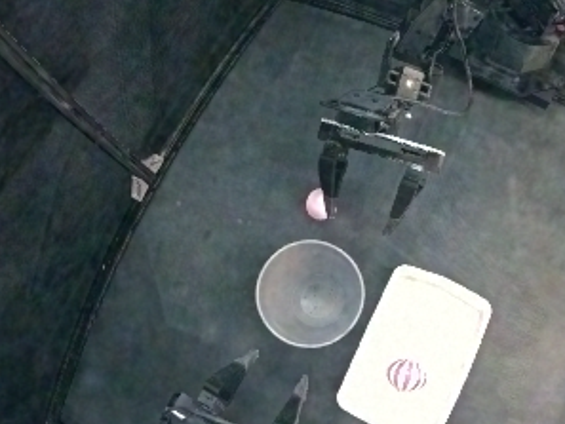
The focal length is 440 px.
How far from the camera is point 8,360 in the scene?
0.517 metres

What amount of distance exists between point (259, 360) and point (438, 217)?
0.325 m

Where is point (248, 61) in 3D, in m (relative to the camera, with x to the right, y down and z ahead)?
(-0.068, -0.254, 0.726)

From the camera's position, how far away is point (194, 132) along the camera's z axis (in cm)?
70.3

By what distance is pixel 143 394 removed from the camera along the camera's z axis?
600 millimetres

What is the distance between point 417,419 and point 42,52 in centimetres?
63.9

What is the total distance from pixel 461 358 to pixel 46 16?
0.655m

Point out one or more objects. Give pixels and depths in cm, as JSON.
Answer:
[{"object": "grey rounded container", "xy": [330, 320], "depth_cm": 57.8}, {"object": "pale pink tray", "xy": [430, 322], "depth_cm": 55.4}]

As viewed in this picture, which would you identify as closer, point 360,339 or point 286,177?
point 360,339

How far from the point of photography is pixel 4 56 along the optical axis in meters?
0.337

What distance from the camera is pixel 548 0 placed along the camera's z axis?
0.482 meters

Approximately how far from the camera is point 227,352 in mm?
596

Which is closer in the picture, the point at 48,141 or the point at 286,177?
the point at 48,141

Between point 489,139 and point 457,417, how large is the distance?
0.422 m

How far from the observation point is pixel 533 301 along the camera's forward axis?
53.6 cm

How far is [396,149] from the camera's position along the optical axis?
25.04 inches

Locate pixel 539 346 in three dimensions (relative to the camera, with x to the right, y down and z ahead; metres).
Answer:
(0.353, 0.195, 0.517)

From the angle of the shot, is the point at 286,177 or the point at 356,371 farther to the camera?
the point at 286,177
